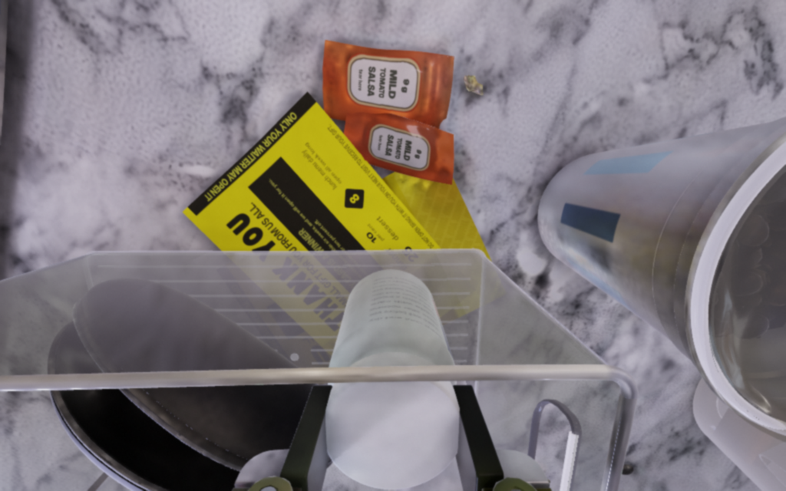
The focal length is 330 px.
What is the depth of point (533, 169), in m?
0.20
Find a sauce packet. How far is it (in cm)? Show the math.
Pixel: (390, 86)
Endpoints: (323, 78), (450, 94)
Apparent span = sqrt((450 - 323)**2 + (94 - 78)**2) = 128 px
Real span ~ 7.0 cm
Distance = focal length * real span / apparent span = 330 * 7.0 / 128 = 18.0 cm
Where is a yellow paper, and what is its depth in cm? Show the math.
Pixel: (450, 212)
Endpoints: (425, 230), (462, 198)
Apparent span = sqrt((462 - 425)**2 + (230 - 198)**2) = 49 px
Real span ~ 2.9 cm
Distance = focal length * real span / apparent span = 330 * 2.9 / 49 = 19.5 cm
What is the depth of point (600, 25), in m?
0.18
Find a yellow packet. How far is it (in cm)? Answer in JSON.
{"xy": [300, 186], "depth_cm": 19.4}
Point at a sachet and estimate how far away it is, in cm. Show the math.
Pixel: (401, 146)
Endpoints: (343, 130), (453, 158)
Apparent span = sqrt((453 - 343)**2 + (158 - 130)**2) = 114 px
Real span ~ 6.4 cm
Distance = focal length * real span / apparent span = 330 * 6.4 / 114 = 18.5 cm
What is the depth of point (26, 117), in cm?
18.6
